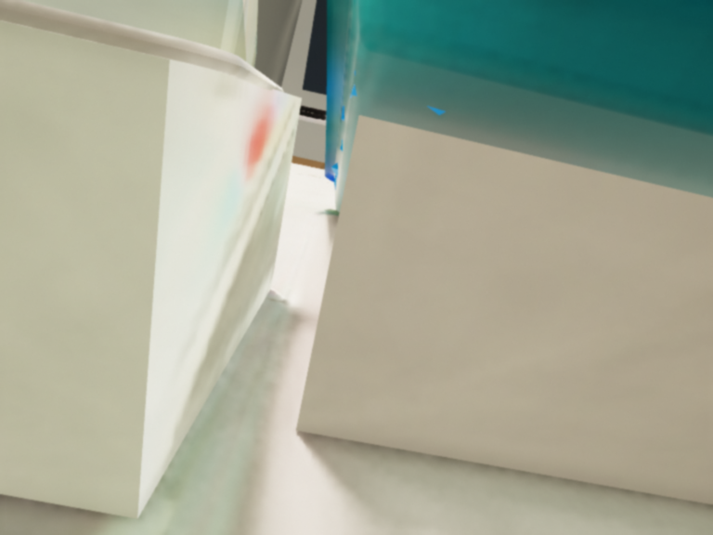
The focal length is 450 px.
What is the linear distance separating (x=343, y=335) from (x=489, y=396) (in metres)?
0.046

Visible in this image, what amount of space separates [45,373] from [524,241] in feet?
0.359

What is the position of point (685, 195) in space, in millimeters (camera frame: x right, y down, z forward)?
(81, -18, 110)

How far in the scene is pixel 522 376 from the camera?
126mm

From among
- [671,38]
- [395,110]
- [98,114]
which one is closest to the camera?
[98,114]

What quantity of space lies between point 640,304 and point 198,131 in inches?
4.59

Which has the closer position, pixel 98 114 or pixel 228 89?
pixel 98 114

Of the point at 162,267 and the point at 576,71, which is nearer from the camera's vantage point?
the point at 162,267

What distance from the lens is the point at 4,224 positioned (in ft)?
0.251

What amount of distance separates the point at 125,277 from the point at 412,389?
3.23 inches

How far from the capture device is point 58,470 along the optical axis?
9.3cm

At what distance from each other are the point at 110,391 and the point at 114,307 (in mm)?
18

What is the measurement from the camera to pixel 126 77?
69 millimetres

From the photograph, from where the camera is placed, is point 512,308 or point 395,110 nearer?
point 512,308

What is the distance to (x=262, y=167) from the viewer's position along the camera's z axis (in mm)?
148

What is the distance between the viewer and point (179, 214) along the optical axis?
0.277ft

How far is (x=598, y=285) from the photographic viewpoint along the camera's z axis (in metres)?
0.118

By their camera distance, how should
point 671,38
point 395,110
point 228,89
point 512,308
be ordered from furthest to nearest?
point 395,110
point 671,38
point 512,308
point 228,89

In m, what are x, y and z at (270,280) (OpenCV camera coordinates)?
(-0.042, 0.006, 0.221)

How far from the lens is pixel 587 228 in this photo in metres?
0.113

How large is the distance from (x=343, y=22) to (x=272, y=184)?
0.079 meters

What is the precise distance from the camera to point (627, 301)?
119 mm

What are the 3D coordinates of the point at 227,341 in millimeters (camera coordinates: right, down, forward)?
(-43, 25, 151)
